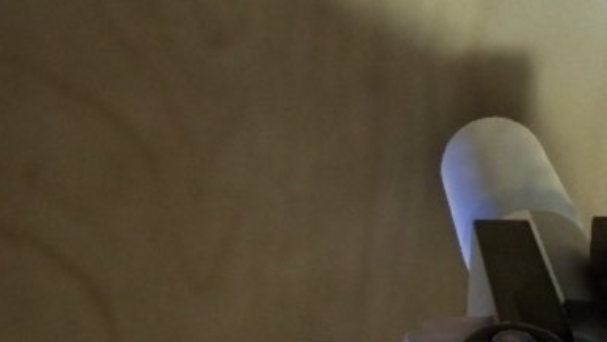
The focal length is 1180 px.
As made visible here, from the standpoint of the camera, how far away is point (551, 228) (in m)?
0.176

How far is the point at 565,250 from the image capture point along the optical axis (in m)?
0.169

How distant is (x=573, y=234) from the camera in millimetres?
176

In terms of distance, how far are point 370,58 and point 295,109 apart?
19 millimetres

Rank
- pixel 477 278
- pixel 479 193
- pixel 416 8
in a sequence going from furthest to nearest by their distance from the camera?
pixel 416 8 → pixel 479 193 → pixel 477 278

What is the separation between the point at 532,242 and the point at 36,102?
131 millimetres

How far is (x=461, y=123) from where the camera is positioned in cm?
25.0

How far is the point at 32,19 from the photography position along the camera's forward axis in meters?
0.247

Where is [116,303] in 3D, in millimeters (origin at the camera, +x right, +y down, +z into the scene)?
(-42, 30, 268)

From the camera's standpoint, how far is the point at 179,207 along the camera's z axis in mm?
260

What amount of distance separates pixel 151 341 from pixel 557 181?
0.360 ft

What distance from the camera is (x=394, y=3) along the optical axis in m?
0.242

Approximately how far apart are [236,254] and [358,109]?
0.142 ft

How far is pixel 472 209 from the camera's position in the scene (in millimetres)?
196

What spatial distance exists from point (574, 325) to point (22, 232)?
147 mm

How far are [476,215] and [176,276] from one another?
0.304ft

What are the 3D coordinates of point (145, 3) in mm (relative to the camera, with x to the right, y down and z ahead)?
(-33, -35, 245)

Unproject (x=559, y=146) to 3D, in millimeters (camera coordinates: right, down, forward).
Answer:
(55, -5, 251)

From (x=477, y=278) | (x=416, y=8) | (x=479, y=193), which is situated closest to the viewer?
(x=477, y=278)

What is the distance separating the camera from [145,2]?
24.4cm

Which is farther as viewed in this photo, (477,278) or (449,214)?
(449,214)

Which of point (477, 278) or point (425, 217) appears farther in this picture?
point (425, 217)
